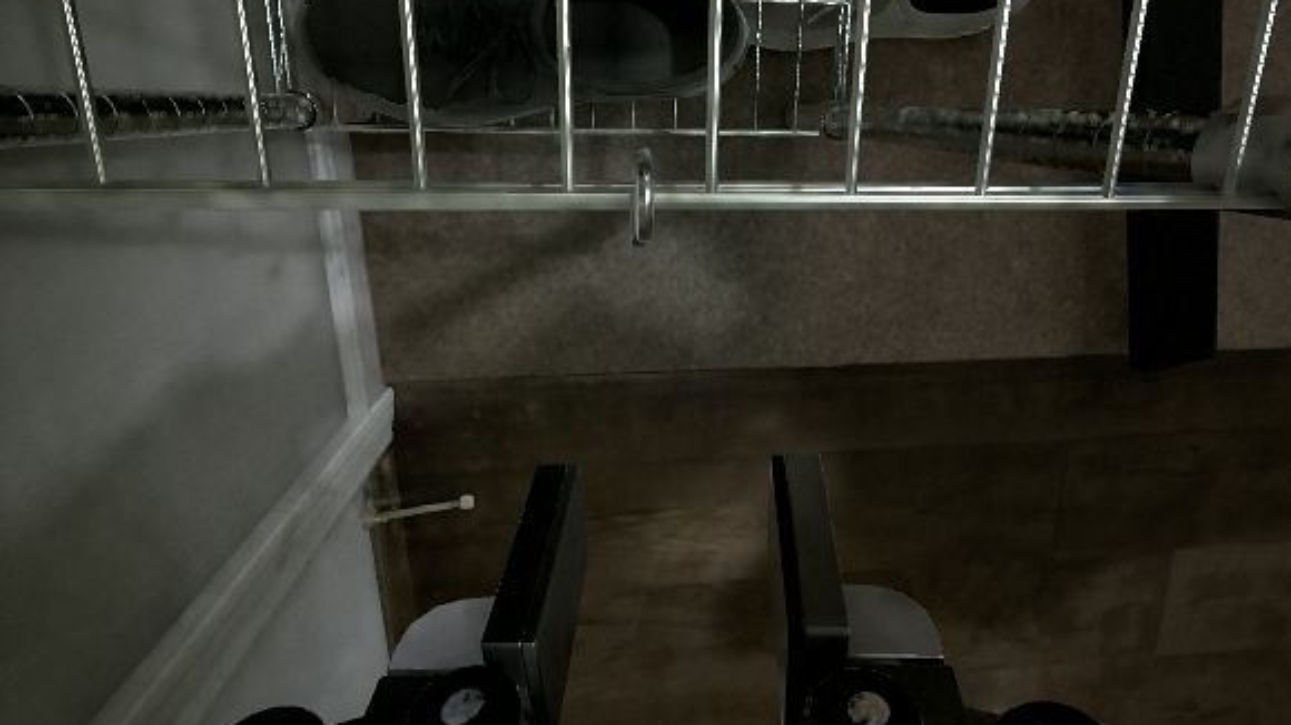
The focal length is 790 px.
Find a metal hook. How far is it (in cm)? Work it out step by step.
Location: (646, 219)
Endpoints: (642, 145), (642, 246)
Apparent size = 246 - 145 = 101 px
Actual size ≈ 2.2 cm
Depth = focal length · actual size / apparent size = 790 · 2.2 / 101 = 17.2 cm
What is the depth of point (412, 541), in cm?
82.1
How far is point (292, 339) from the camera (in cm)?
58.4
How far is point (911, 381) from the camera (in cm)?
83.3
